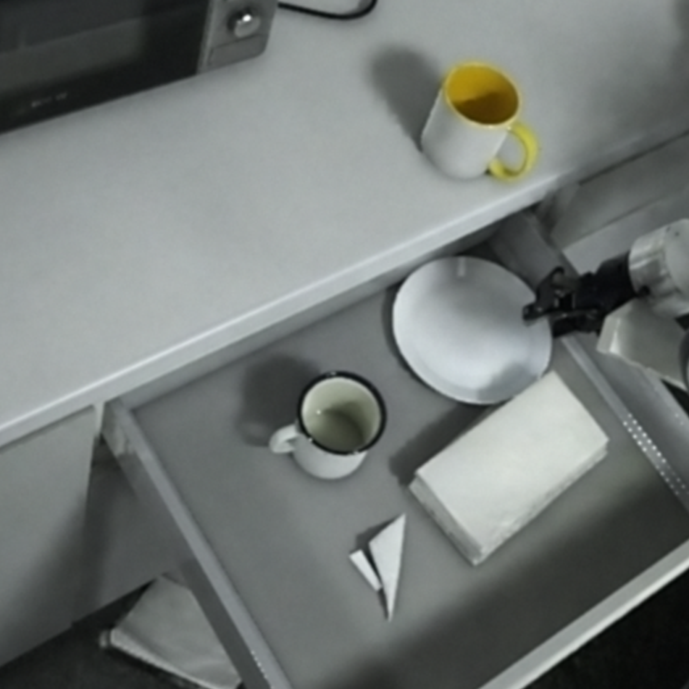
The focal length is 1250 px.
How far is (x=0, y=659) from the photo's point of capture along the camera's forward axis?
1.713m

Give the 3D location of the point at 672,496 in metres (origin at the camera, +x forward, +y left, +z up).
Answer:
(1.407, -0.368, -0.169)

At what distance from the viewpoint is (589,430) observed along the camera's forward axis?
1.368 m

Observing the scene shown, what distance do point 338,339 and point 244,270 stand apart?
236 mm

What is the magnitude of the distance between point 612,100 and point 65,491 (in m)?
0.731

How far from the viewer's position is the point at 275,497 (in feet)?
4.317

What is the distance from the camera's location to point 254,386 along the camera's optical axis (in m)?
1.368

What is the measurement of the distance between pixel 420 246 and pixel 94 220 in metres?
0.325

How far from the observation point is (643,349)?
120.0 cm

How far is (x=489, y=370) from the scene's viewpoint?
1.431 m

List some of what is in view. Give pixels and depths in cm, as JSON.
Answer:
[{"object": "white plate", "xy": [483, 363], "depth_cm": 143.3}, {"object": "white mug", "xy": [470, 142], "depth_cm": 125.0}]

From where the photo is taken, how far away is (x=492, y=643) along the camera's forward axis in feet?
4.236

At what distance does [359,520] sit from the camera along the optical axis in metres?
1.322

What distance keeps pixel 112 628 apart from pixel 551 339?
2.815ft

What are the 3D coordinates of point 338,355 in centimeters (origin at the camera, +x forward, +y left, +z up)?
(140.5, 0.6, -1.1)
